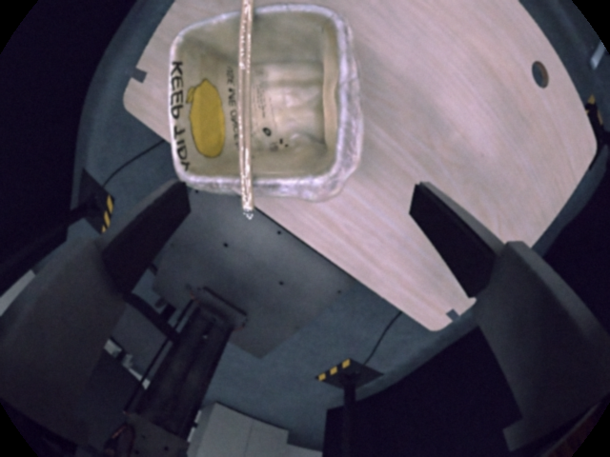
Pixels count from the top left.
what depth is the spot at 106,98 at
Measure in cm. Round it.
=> 81cm
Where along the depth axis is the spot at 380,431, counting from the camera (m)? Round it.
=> 1.04m
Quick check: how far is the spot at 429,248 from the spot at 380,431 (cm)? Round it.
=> 138cm
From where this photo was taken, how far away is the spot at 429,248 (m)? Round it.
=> 0.37m
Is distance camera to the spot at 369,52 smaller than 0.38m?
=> yes
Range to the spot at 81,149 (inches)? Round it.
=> 37in
